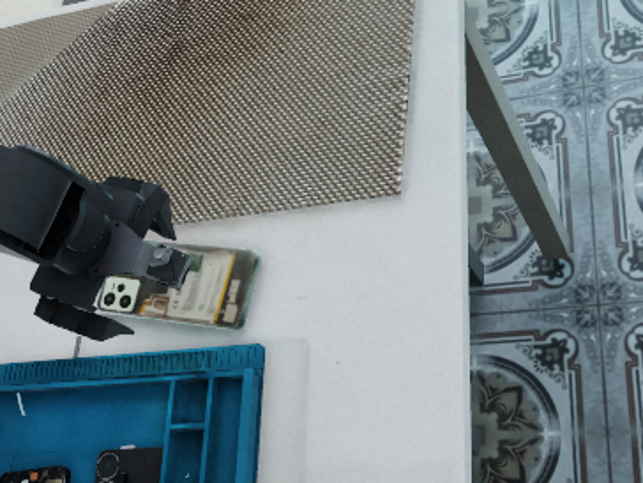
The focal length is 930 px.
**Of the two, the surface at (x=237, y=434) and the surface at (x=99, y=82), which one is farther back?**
the surface at (x=99, y=82)

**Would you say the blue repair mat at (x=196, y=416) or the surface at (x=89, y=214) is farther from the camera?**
the blue repair mat at (x=196, y=416)

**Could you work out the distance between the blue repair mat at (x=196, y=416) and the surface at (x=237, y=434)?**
4.5 centimeters

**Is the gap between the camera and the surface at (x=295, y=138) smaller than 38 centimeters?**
no

